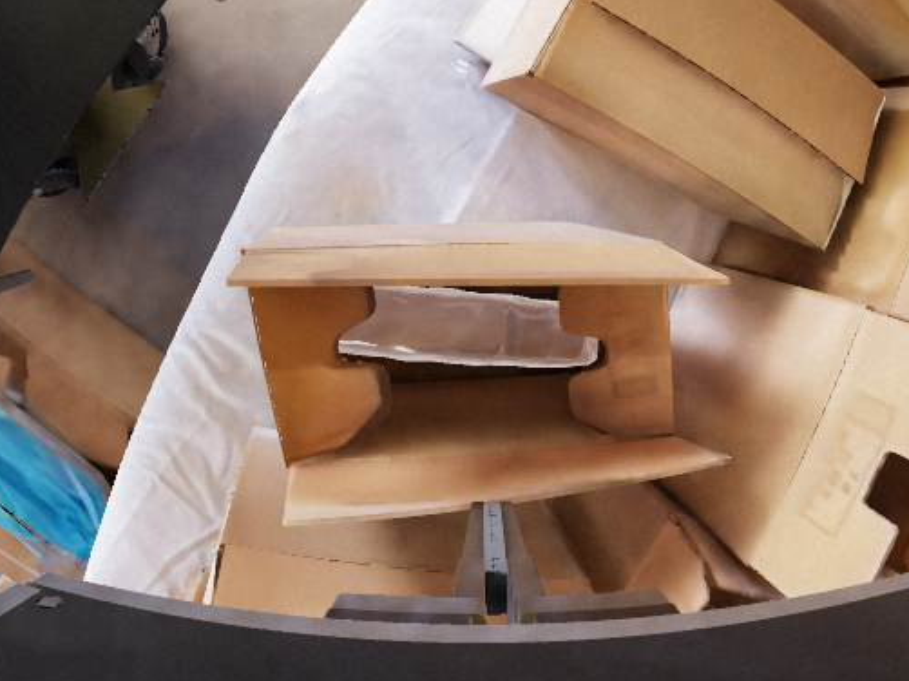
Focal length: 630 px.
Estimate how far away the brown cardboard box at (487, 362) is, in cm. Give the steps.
True span ≈ 17.3 cm
Opposite edges: (266, 378), (671, 349)
Apparent span = sqrt((671 - 266)^2 + (378 - 349)^2) = 406 px
Distance = focal length * true span / apparent span = 630 * 17.3 / 406 = 26.8 cm
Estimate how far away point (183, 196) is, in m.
0.885
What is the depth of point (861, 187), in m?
0.286
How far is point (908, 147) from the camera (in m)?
0.261
